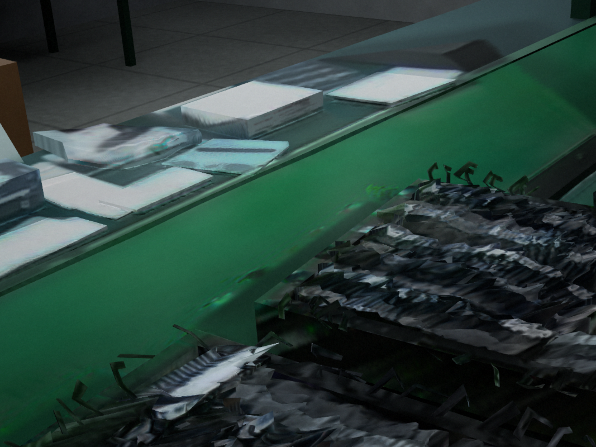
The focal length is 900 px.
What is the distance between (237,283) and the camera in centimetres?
84.3

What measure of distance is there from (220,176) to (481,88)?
0.492 meters

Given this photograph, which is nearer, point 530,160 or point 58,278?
point 58,278

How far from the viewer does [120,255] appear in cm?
91.2

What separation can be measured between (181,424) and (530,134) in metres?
0.767

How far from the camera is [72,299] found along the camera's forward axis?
2.728ft

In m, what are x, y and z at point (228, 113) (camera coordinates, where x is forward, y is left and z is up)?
(1.258, 0.098, 0.154)

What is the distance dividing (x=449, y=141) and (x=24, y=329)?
61.8 cm

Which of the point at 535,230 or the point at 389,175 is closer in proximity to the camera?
the point at 535,230

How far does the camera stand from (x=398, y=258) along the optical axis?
0.742m

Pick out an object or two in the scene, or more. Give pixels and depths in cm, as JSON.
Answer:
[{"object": "large dark grey tray", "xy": [406, 410], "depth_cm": 56.1}]

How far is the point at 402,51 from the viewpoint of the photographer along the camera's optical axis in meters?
1.651

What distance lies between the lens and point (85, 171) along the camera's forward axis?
115.7cm

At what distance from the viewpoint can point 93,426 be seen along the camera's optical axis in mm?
547

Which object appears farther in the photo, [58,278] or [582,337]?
[58,278]

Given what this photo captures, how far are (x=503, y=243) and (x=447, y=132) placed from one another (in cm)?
45.6

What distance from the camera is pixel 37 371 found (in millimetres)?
723

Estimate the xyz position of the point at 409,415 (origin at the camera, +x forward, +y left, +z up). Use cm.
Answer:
(55.6, -6.9, -11.9)
